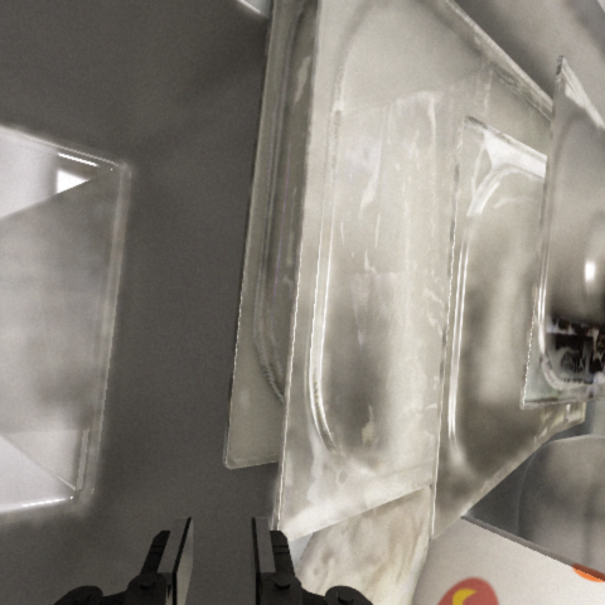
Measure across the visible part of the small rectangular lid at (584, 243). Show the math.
True span ≈ 27.1 cm
Endpoints: (567, 404), (599, 114)
Apparent span = sqrt((599 - 567)^2 + (404 - 114)^2) = 292 px
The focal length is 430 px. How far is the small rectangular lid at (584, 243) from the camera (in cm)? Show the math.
Distance from the camera = focal length * true span / apparent span = 430 * 27.1 / 292 = 39.9 cm
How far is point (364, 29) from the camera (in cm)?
22.2
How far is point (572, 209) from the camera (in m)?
0.35
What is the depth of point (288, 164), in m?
0.23
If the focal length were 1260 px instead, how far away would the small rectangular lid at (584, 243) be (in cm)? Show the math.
Distance from the camera = focal length * true span / apparent span = 1260 * 27.1 / 292 = 116.9 cm
